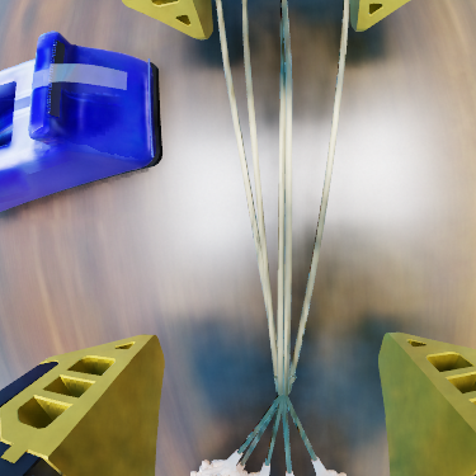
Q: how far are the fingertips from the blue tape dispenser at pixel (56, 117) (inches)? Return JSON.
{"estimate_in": 4}
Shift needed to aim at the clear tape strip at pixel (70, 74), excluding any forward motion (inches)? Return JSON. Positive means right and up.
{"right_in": -3, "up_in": 3}
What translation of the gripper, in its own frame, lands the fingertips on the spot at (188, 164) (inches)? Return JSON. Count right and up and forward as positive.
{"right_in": -1, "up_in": 2, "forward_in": 3}
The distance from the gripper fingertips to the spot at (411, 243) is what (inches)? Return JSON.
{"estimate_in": 3}
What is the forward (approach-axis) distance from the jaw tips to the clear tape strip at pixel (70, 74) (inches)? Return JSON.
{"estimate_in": 1}
